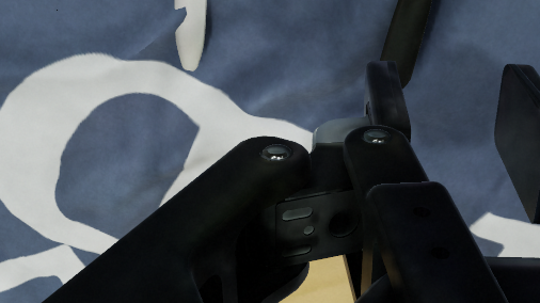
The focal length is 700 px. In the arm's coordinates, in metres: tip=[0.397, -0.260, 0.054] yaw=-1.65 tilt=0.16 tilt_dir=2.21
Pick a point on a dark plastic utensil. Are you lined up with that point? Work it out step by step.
Dark plastic utensil: at (406, 14)
Spot straight below the gripper: (441, 9)
Error right in the image ≈ -0.011 m
Error up in the image ≈ 0.001 m
Image right, in the arm's axes = (cos(yaw), sin(yaw)) = (cos(-1.65), sin(-1.65)) = (-0.079, -0.997)
Image up, in the arm's axes = (-sin(yaw), cos(yaw)) = (0.997, -0.079)
Move = error right · image right + error up · image up = -0.011 · (-0.079, -0.997) + 0.001 · (0.997, -0.079) = (0.002, 0.011) m
Target = tip + move = (0.397, -0.260) + (0.002, 0.011) = (0.399, -0.249) m
Length of the move = √(0.002² + 0.011²) = 0.011 m
Lined up (within 0.02 m)? 0.011 < 0.02, so yes
